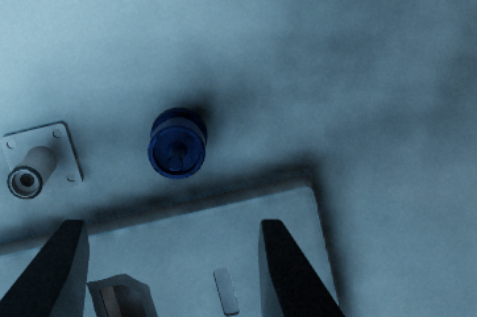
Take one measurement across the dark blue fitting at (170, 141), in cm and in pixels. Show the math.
Real span ≈ 1.3 cm
Edges: (150, 138), (205, 147)
Apparent span = √((205 - 150)² + (147 - 138)²) = 56 px
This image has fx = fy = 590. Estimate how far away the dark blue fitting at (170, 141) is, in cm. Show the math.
Depth = focal length · real span / apparent span = 590 · 1.3 / 56 = 13.7 cm
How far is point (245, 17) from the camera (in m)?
0.15
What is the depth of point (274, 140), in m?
0.15
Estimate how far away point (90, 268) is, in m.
0.15
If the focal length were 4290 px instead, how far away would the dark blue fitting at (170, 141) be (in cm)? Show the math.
Depth = focal length · real span / apparent span = 4290 · 1.3 / 56 = 99.6 cm
